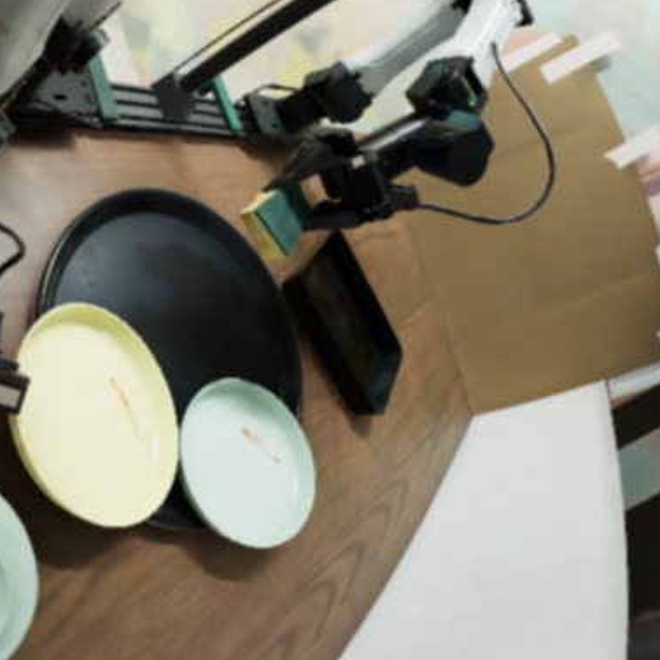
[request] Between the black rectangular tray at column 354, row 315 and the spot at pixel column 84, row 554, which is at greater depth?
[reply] the black rectangular tray at column 354, row 315
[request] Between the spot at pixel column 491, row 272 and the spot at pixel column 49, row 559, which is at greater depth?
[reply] the spot at pixel column 491, row 272
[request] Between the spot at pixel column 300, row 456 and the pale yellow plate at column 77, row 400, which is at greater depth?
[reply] the spot at pixel column 300, row 456
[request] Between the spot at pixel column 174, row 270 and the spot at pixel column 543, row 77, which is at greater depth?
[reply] the spot at pixel column 543, row 77
